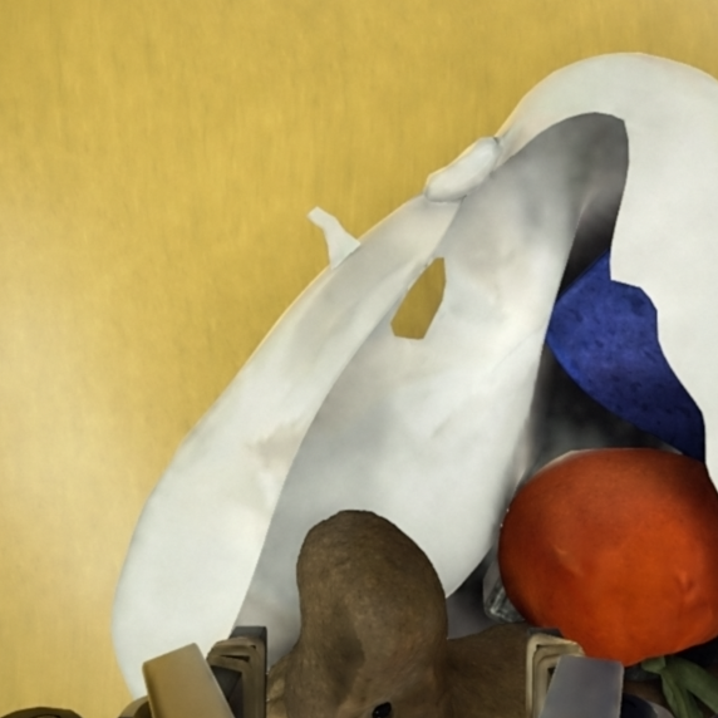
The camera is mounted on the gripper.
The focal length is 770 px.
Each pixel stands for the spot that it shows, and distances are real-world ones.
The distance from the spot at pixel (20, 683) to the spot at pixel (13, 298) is 18 centimeters.
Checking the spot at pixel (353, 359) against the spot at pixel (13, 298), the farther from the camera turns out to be the spot at pixel (13, 298).
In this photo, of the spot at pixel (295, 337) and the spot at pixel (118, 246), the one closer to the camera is the spot at pixel (295, 337).
